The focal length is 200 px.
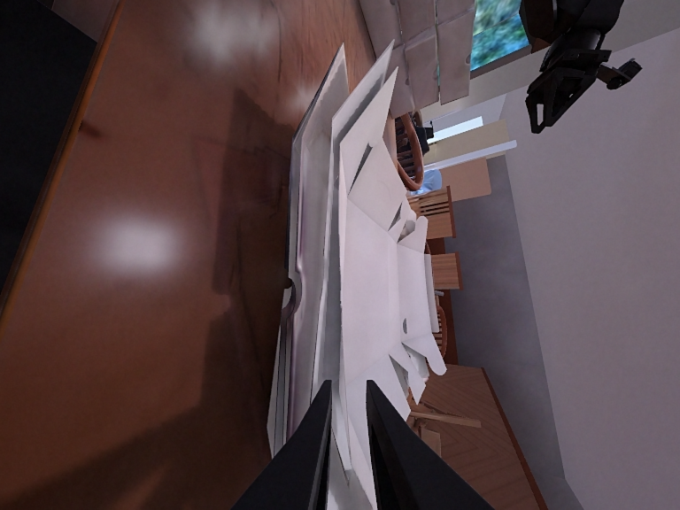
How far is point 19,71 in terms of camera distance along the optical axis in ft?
1.113

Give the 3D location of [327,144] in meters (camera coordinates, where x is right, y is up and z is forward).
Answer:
(-0.009, 0.074, 0.133)

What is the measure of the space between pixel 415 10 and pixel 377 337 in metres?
0.642

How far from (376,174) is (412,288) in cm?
23.3

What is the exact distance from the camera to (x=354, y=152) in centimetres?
13.8

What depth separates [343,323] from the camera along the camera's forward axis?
16.5 cm

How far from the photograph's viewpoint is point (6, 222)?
0.316 m

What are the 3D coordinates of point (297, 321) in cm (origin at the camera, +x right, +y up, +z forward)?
(-2.0, -3.2, 9.4)

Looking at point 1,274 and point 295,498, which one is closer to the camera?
point 295,498

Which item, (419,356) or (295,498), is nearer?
(295,498)

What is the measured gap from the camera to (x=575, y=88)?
1.166 ft

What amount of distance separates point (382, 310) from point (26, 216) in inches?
23.68

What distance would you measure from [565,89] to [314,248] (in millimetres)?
575

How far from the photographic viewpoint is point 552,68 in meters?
0.368

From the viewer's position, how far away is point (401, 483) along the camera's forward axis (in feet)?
0.138

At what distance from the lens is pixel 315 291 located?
131 mm

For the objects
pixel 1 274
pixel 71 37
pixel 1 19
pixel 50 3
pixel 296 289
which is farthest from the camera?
pixel 50 3
